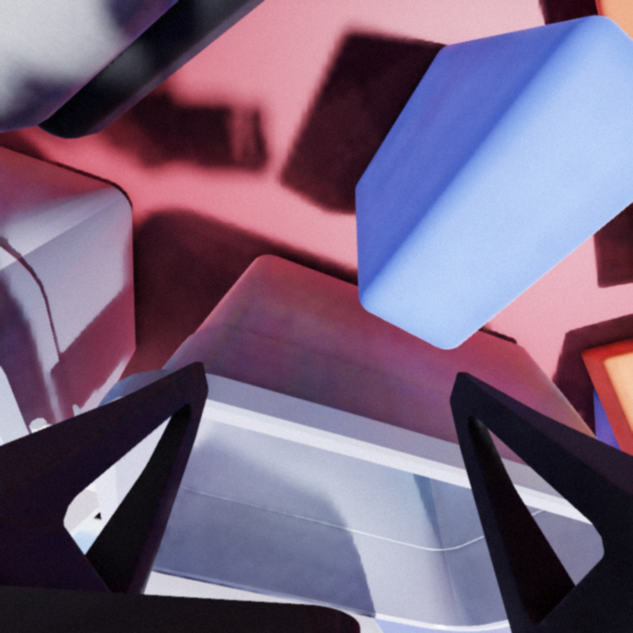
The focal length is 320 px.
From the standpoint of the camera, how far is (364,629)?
42.0 cm

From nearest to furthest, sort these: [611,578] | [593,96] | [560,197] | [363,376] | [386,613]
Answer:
[611,578]
[593,96]
[560,197]
[363,376]
[386,613]

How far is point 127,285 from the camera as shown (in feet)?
1.42

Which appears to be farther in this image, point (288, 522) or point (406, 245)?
point (288, 522)

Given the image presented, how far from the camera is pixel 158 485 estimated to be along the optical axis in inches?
3.59

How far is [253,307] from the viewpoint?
0.968 ft

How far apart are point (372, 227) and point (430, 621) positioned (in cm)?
55.3

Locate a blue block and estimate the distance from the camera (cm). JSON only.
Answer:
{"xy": [451, 196], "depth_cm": 14.5}

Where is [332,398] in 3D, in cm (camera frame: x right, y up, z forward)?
(1.2, -5.9, 23.2)

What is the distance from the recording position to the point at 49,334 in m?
0.27

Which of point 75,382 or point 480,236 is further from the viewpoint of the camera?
point 75,382

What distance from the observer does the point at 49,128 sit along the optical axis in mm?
246

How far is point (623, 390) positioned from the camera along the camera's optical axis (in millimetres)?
404

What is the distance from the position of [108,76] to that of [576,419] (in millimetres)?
523

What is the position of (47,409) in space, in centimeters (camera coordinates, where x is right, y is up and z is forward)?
(-25.1, -8.6, 29.8)

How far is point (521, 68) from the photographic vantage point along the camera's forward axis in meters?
0.13

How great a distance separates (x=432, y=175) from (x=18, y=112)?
236 mm

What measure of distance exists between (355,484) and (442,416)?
345mm
